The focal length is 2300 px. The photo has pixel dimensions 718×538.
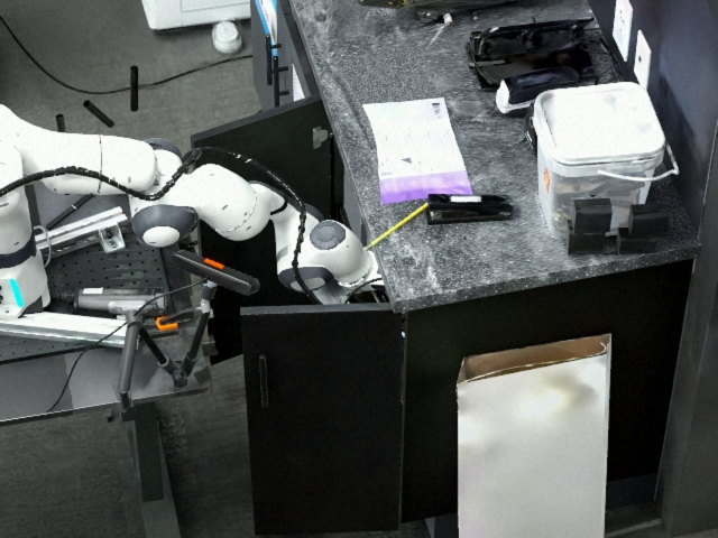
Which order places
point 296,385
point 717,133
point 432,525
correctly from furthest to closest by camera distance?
point 432,525 → point 296,385 → point 717,133

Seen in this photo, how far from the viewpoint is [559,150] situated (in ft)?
14.04

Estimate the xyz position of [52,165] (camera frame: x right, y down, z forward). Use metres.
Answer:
(-0.558, -0.189, 4.184)

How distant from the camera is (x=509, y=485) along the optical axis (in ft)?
15.47

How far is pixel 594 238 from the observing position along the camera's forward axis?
4.41m

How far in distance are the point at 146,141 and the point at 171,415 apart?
3.595 feet

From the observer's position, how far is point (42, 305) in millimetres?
4409

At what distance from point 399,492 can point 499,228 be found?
2.312 feet

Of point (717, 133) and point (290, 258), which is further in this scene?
point (290, 258)

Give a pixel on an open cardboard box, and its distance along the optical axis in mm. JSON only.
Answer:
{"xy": [559, 463], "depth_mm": 4705}

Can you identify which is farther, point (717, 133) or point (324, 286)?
point (324, 286)

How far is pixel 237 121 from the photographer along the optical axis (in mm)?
4738

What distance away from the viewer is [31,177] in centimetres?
413.9

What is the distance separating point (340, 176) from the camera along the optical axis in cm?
497.7

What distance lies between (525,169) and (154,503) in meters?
1.12

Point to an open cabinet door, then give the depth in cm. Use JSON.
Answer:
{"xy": [337, 434], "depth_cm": 467.8}

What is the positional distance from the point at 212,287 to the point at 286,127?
732 millimetres

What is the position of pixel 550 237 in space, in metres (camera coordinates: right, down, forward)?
(0.372, -0.062, 4.473)

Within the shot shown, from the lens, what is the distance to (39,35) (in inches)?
241.32
